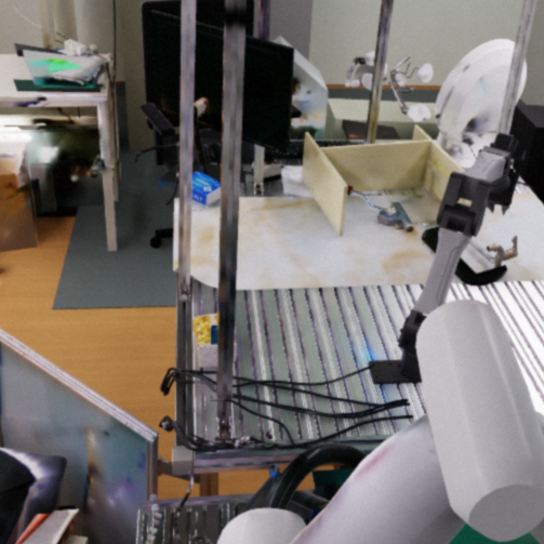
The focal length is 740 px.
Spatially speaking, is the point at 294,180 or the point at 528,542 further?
the point at 294,180

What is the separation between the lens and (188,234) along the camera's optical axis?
1822 millimetres

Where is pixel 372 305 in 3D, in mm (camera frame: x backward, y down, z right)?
(-1916, 87, 261)

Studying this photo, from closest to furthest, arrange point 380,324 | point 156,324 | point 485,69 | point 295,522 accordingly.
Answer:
point 295,522 → point 380,324 → point 485,69 → point 156,324

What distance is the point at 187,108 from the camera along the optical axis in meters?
1.649

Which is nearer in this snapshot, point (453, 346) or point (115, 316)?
point (453, 346)

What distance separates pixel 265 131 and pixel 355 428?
1.011 meters

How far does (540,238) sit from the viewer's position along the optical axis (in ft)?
7.310

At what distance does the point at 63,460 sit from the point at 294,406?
57.0cm

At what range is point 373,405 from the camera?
1.600 m

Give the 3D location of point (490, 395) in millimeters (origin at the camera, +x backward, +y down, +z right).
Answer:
(-635, 106, 187)

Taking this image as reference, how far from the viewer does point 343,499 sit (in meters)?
0.725

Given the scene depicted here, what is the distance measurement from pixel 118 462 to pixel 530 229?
1.395 m

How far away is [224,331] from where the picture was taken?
140.9cm

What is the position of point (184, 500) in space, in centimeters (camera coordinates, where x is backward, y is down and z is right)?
(-139.6, 42.3, -16.2)

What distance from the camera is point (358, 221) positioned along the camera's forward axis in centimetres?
226.8

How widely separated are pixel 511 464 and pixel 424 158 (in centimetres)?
193.1

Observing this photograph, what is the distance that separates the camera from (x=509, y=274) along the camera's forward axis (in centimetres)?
206.0

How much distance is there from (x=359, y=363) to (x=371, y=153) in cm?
86.7

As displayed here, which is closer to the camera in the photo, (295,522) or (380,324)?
(295,522)

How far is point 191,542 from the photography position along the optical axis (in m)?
1.372

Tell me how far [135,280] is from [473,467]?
2.745 m

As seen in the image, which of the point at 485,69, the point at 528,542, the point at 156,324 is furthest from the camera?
the point at 156,324
